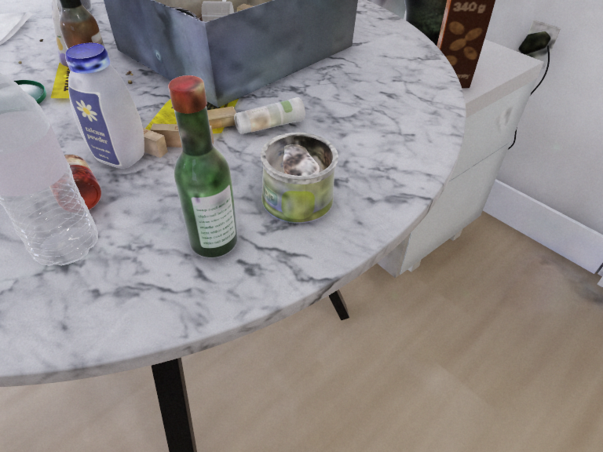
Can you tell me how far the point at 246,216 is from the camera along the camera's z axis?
1.611ft

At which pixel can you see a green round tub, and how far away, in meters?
[295, 164], 0.476 meters

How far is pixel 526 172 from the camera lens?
1420mm

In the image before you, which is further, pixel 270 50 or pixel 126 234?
pixel 270 50

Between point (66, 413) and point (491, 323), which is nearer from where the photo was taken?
point (66, 413)

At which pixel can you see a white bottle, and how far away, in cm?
(100, 96), 47.3 cm

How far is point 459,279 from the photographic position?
1380 mm

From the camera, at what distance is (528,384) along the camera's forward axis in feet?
3.756

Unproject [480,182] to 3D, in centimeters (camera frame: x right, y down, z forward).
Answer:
(49.9, -12.1, 125.6)

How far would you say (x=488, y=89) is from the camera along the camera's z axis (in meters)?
0.973

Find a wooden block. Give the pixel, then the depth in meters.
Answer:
[152,145], 0.551 meters

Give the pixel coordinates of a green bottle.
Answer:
(216, 235)

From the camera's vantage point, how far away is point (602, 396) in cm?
112.6

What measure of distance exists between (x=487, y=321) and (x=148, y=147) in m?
1.078

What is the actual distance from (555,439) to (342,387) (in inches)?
19.82

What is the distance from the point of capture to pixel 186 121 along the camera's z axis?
346 millimetres

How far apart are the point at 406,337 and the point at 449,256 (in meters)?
0.348

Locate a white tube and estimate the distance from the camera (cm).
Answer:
(267, 116), 58.8 cm

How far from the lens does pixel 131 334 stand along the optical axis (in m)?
0.386

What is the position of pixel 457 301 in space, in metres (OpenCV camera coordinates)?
(0.456, 0.222, 1.322)

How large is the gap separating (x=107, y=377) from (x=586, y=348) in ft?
4.153
